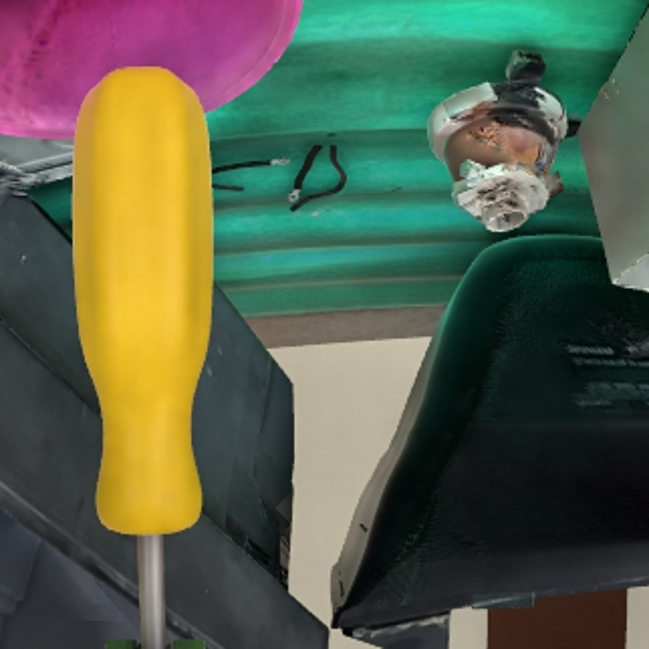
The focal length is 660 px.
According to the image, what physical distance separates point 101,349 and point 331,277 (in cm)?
60.7

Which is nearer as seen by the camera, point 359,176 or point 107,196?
point 107,196

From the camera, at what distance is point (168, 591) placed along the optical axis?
34.9cm

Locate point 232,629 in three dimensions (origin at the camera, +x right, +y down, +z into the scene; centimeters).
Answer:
(-5.5, 19.7, 38.9)

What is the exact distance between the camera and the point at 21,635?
2.207 feet

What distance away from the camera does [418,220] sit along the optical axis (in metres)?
0.608

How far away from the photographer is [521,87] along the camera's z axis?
1.192ft

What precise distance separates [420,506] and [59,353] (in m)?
0.267

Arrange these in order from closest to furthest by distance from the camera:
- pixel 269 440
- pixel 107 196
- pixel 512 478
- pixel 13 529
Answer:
pixel 107 196
pixel 512 478
pixel 269 440
pixel 13 529

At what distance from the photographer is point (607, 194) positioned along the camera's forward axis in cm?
36.9

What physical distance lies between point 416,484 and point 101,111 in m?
0.389

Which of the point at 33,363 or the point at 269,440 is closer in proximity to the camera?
the point at 33,363

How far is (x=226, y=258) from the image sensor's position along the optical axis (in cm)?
67.2

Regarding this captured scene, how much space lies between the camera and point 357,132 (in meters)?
0.447

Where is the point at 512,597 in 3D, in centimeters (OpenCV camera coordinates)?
(13.5, 17.5, 40.9)

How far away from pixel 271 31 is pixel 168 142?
0.152 feet

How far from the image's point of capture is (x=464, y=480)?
45.8 centimetres
